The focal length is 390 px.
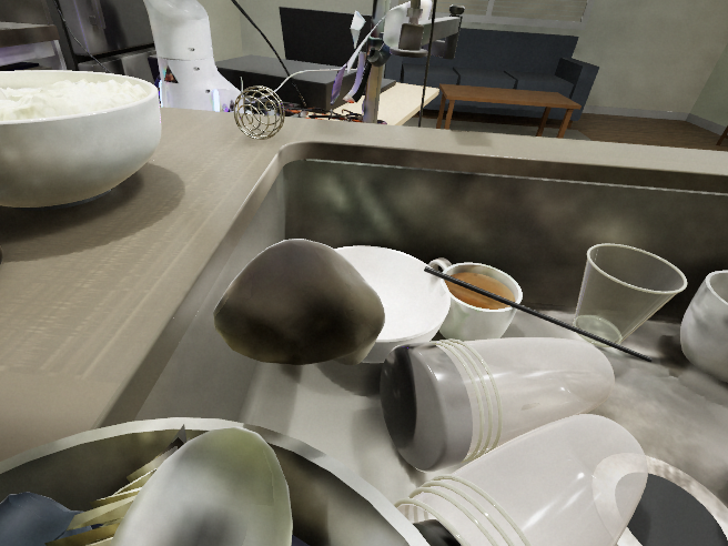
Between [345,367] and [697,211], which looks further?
[697,211]

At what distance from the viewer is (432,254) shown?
0.50 meters

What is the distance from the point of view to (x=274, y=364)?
0.41 meters

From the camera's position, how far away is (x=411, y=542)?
0.242 feet

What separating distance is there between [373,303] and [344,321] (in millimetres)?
11

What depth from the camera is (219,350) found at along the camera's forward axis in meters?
0.28

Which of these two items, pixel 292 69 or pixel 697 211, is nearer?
pixel 697 211

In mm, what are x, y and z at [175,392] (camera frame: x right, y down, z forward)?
(-104, 66, 211)

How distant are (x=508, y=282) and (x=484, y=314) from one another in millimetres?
74

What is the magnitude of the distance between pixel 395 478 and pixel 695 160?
0.49 meters

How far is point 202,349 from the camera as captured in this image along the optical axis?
0.24 metres

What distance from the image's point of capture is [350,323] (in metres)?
0.08

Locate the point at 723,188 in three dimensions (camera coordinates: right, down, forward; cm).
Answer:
(38.4, -9.1, 44.9)

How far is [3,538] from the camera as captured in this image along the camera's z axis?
0.07 metres

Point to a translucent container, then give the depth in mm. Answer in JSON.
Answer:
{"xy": [547, 382], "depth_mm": 322}

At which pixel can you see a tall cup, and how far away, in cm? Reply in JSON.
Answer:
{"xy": [633, 272], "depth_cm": 48.4}

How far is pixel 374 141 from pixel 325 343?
15.75 inches

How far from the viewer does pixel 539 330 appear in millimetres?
493
